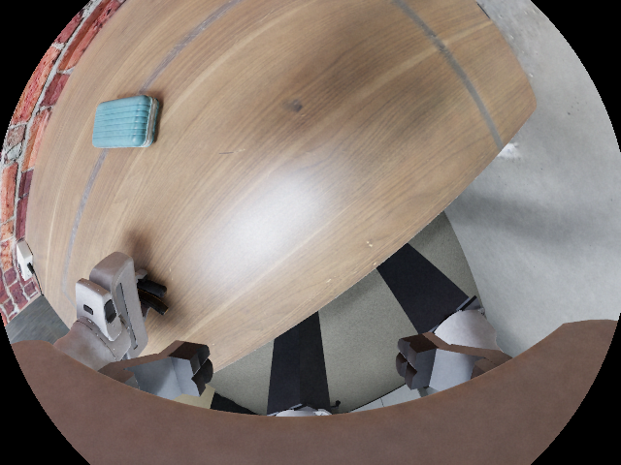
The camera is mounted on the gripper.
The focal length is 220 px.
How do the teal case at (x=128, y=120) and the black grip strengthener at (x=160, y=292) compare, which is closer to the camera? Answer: the teal case
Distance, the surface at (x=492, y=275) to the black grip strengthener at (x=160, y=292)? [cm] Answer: 162.6cm
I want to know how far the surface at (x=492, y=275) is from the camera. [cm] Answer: 106.4cm
